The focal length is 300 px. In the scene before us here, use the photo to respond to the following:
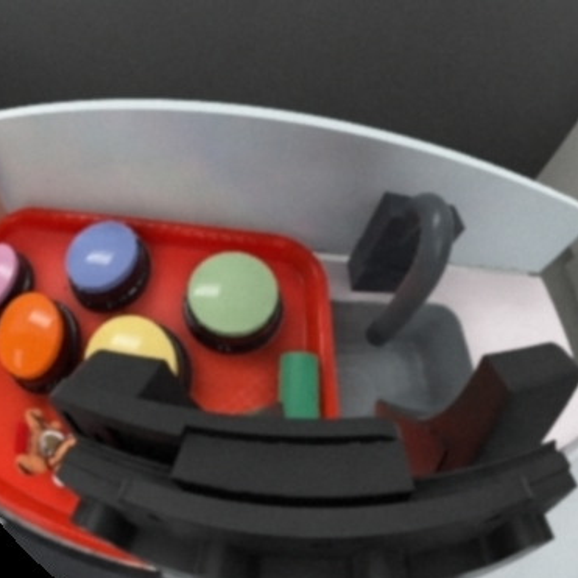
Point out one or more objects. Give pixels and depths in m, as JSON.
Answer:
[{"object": "orange button", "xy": [25, 340], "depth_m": 0.165}, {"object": "orange tiger plush toy", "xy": [50, 433], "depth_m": 0.145}, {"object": "light green button", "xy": [229, 323], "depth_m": 0.211}, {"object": "blue button", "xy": [111, 248], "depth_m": 0.219}]

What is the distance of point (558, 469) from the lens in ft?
0.080

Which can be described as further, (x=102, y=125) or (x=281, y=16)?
(x=281, y=16)

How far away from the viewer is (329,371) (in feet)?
0.739

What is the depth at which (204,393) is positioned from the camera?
0.215 metres

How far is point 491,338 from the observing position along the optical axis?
30.4 centimetres

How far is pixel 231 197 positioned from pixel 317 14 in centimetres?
181.7

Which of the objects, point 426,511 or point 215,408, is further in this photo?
point 215,408

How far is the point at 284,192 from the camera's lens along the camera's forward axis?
10.04 inches

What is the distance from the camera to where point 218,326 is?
0.209m

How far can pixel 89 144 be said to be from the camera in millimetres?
199

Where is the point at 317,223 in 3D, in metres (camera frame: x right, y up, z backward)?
(0.028, 0.066, -0.290)

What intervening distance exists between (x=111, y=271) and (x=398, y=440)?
0.240m

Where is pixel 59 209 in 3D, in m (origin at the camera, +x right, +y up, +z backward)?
(-0.263, 0.076, -0.258)

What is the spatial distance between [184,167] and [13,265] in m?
0.195

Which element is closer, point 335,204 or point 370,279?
point 335,204

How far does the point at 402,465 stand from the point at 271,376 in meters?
0.208

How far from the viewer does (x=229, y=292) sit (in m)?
0.219
